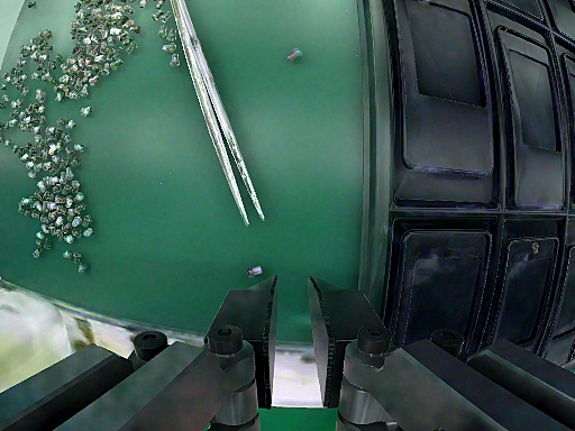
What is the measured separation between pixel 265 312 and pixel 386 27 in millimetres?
134

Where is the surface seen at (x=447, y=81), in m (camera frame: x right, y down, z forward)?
(0.083, -0.069, 0.118)

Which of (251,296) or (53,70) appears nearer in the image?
(251,296)

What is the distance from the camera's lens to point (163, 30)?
11.2 centimetres

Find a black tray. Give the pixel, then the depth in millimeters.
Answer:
[428, 208], 120 millimeters

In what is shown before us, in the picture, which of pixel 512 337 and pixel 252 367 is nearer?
pixel 252 367

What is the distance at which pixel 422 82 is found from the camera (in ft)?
0.389

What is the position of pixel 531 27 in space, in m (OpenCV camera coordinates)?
(0.166, -0.128, 0.109)

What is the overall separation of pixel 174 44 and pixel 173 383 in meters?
0.142

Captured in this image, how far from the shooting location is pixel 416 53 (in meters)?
0.116

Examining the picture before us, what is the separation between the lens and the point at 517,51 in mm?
111

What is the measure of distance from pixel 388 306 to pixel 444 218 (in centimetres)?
5.2

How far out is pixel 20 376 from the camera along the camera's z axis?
0.082 m

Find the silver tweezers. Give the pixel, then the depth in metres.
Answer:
[182,15], 0.107 metres

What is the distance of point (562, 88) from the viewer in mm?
111

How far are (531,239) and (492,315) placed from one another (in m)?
0.051

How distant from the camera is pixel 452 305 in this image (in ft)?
0.429

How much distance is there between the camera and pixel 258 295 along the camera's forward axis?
74 millimetres

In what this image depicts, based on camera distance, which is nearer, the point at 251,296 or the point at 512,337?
the point at 251,296
